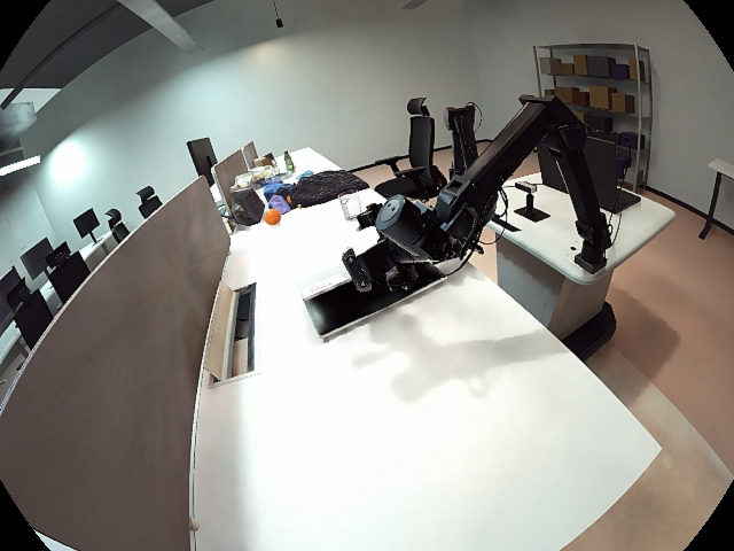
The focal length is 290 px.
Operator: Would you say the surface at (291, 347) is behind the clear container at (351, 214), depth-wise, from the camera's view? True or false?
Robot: false
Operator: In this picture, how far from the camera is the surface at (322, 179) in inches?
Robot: 64.3 inches.
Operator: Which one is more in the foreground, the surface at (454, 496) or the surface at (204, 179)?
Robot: Closer: the surface at (454, 496)
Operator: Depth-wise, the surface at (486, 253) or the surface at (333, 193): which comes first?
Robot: That's the surface at (333, 193).
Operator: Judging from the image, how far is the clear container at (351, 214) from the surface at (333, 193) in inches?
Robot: They're about 16.7 inches apart.
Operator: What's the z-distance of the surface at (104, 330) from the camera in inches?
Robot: I'd say 11.5 inches.
